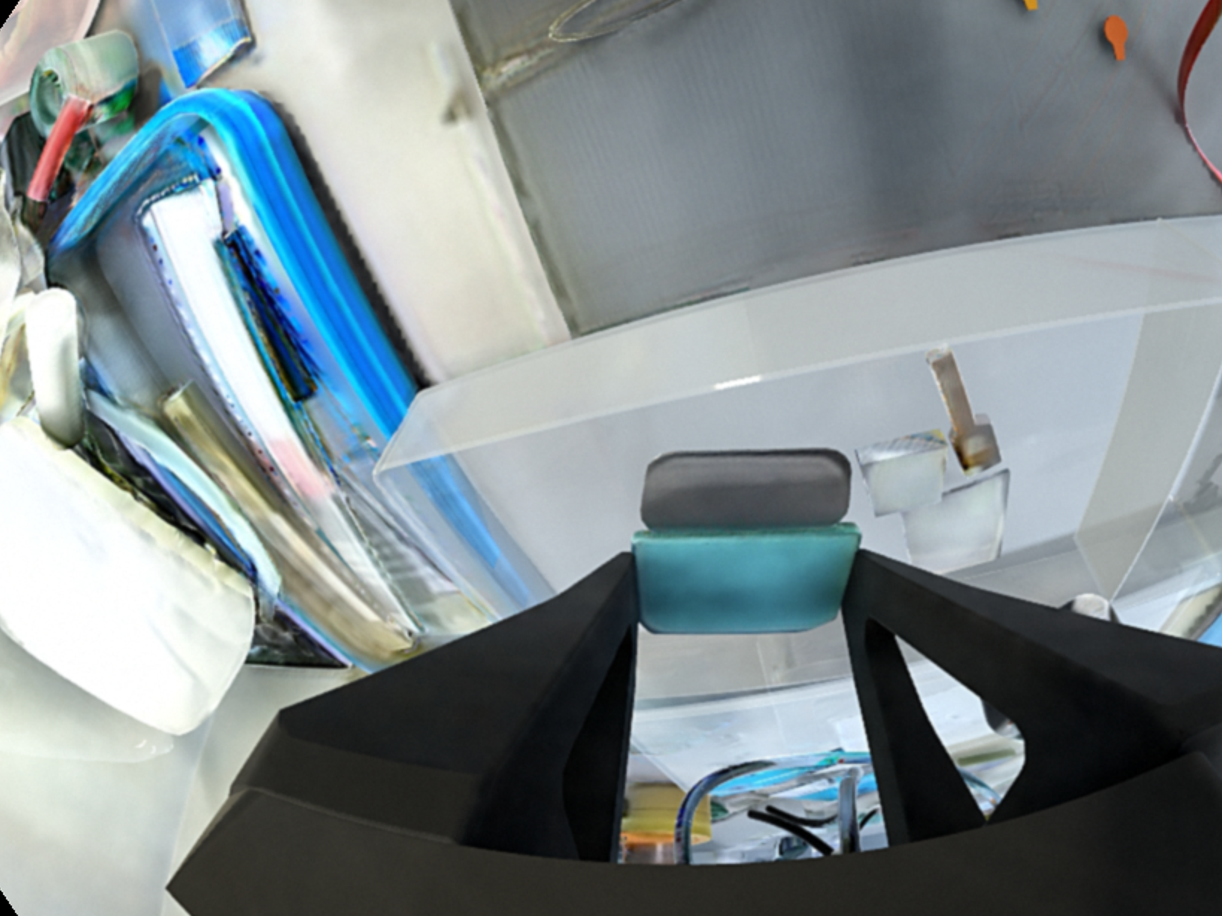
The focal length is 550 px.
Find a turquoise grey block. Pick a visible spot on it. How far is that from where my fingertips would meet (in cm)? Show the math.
Where the fingertips would meet: pixel (743, 580), depth: about 10.4 cm
Turquoise grey block: pixel (736, 518), depth: about 9.6 cm
Ahead = object depth - fingertip depth = 9.6 - 10.4 = -0.8 cm
Right of the fingertips: about -0.2 cm
Down from the fingertips: about -1.3 cm
Straight-line distance = sqrt(ahead^2 + right^2 + down^2) = sqrt((-0.8)^2 + (-0.2)^2 + (-1.3)^2) = 1.5 cm
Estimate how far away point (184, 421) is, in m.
0.102
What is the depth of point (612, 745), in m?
0.077
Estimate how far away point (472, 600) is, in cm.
16.0
